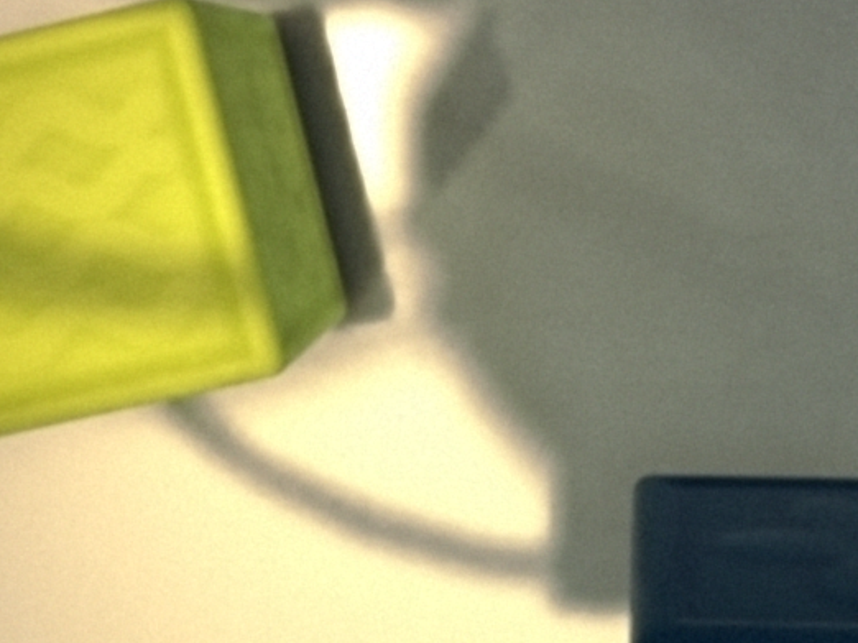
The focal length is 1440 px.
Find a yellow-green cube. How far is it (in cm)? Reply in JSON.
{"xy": [130, 152], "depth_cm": 19.6}
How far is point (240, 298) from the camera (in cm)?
19.9
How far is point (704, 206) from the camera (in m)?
0.250
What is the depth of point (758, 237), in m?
0.251
